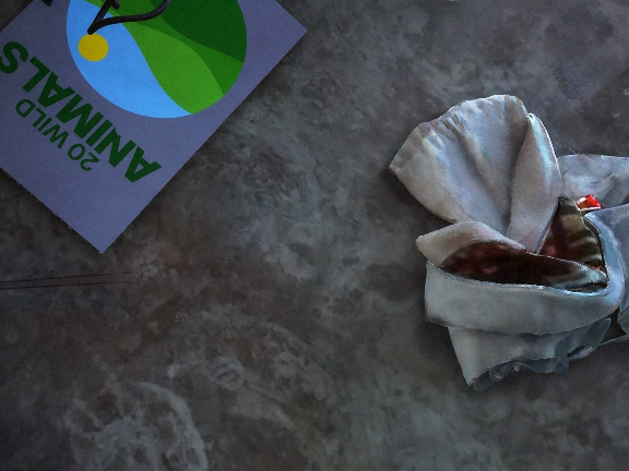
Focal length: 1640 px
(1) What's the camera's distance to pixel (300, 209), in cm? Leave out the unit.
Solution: 116.0
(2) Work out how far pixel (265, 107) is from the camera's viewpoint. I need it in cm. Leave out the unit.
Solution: 117.2
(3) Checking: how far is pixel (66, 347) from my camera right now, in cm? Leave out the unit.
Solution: 108.9
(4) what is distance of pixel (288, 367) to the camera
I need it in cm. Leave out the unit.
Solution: 112.8
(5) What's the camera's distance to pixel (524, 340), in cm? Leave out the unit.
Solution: 111.0
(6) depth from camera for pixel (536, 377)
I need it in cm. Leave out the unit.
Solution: 117.8
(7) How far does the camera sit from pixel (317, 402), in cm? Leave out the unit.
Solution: 112.7
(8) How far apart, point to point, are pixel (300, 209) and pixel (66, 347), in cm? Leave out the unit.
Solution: 19.3
